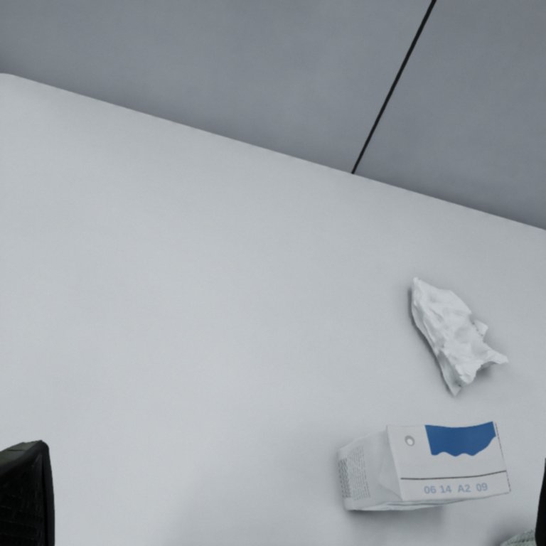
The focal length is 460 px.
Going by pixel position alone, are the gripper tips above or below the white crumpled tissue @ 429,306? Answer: below
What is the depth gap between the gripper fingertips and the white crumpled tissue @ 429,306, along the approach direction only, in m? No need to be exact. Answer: approximately 0.29 metres
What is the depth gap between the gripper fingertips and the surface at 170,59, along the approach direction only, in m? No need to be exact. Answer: approximately 0.36 metres
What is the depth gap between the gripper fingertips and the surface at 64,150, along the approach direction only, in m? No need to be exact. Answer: approximately 0.37 metres
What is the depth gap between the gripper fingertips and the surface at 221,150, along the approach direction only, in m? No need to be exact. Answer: approximately 0.40 metres
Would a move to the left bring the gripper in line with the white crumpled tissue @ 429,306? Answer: no
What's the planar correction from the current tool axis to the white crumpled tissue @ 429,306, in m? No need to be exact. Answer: right 0.12 metres, down 0.05 metres
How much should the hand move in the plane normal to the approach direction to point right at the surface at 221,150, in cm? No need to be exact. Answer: left 6 centimetres, up 9 centimetres
